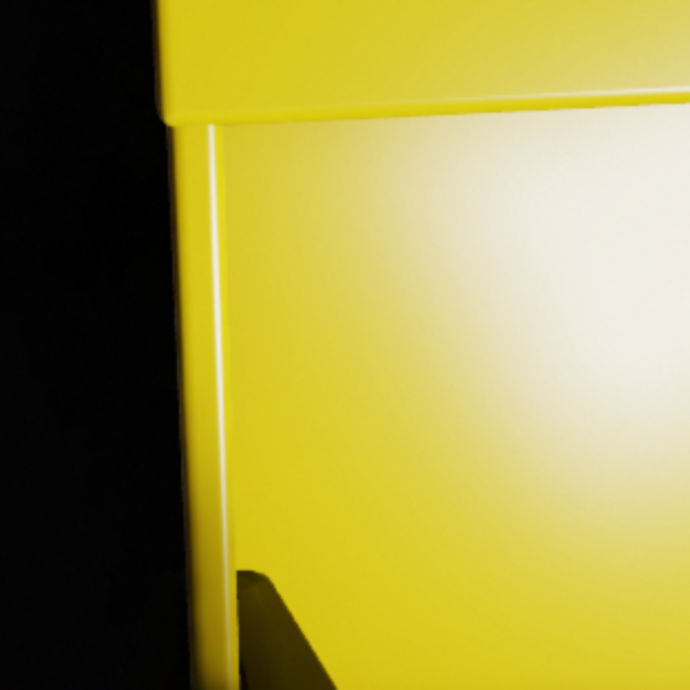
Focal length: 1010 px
Prompt: Estimate depth: the point at (x=487, y=237).
Response: About 13.6 centimetres.

Prompt: What is the distance between the camera and the point at (x=116, y=54)?
Response: About 12.7 centimetres.

Prompt: I'm checking: the point at (x=598, y=580) further than 33 centimetres from the camera?
Response: No.

Prompt: Let me know the depth of the point at (x=368, y=507).
Response: About 14.5 centimetres.

Prompt: How far do you reckon the point at (x=379, y=131) is from the point at (x=100, y=352)?
Response: About 5.0 centimetres.

Prompt: What depth would a depth sensor at the camera report for the point at (x=379, y=131)?
Response: About 12.9 centimetres.

